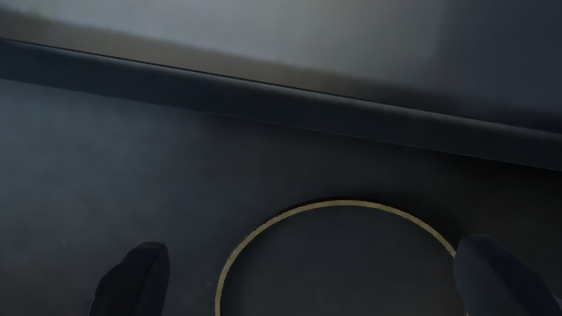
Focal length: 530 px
> Of the thin gold ring @ (x=363, y=203) and point (x=439, y=47), which lies nearer to the camera?
Point (x=439, y=47)
> camera to point (x=396, y=126) distance pls
A rough figure will do. Write numbers in words.
Fifteen centimetres
> So how far away from us is point (x=74, y=40) in this picture? A rough figure will do. Write numbers in words.
Twelve centimetres
> What's the distance to point (x=155, y=77) from the camera position? A rough figure will do. Write numbers in words.
Fourteen centimetres
> Depth check: which is nearer the camera, point (x=392, y=22) or point (x=410, y=115)?
Point (x=392, y=22)
> Tell me how far into the scene point (x=330, y=88) sits, measured from the camera. A rough figure will do. Write numbers in words.
Thirteen centimetres
